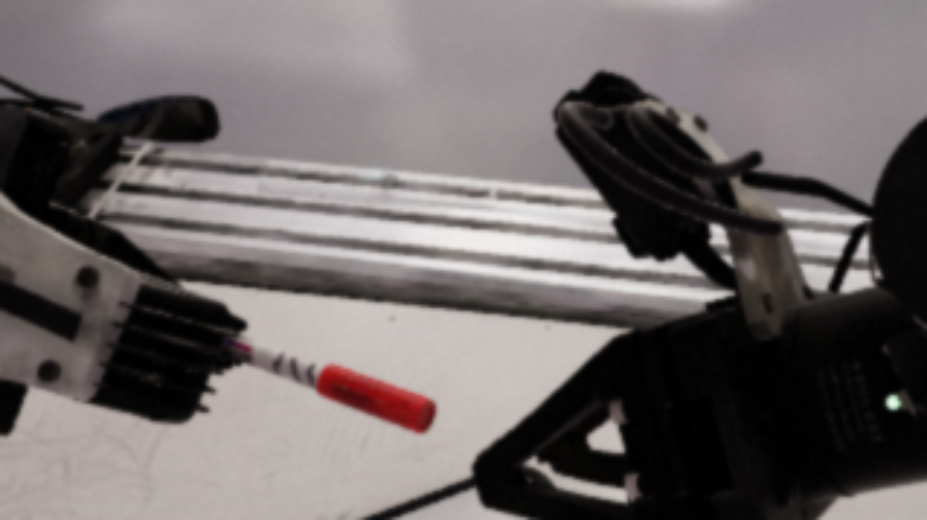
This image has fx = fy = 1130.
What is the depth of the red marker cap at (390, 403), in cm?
40.2
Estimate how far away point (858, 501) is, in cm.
52.5
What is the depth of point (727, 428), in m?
0.291
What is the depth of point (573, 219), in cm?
67.1
